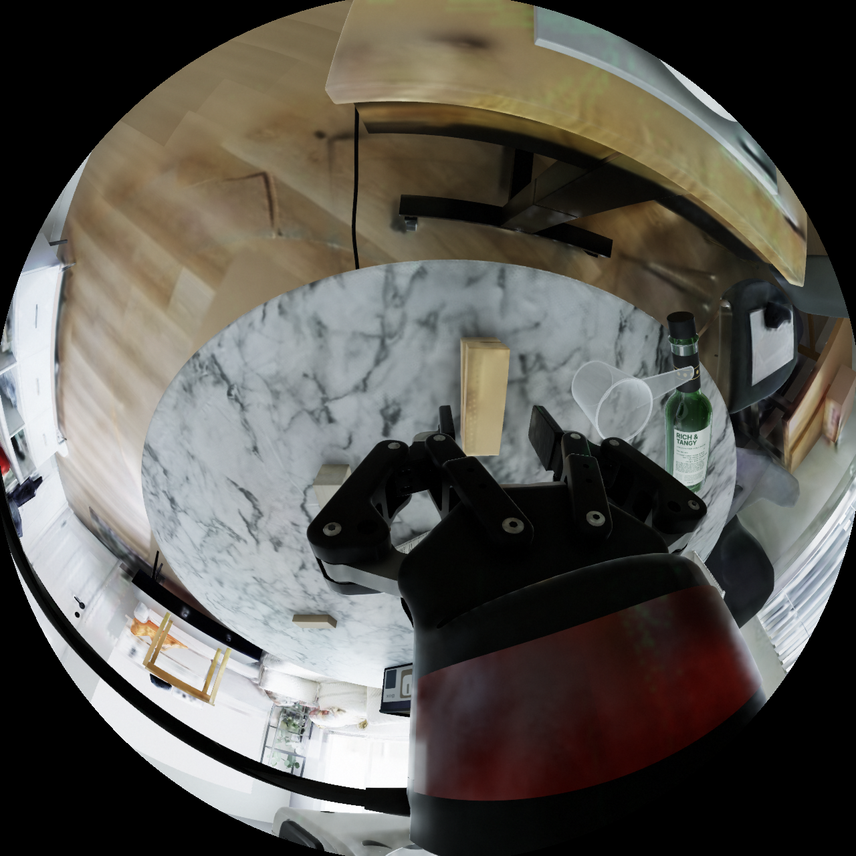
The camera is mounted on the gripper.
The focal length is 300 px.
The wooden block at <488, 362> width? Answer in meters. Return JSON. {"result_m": 0.026}
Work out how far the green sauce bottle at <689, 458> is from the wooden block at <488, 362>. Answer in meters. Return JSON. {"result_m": 0.202}
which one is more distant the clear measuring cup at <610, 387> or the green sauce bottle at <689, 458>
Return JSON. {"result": "green sauce bottle"}
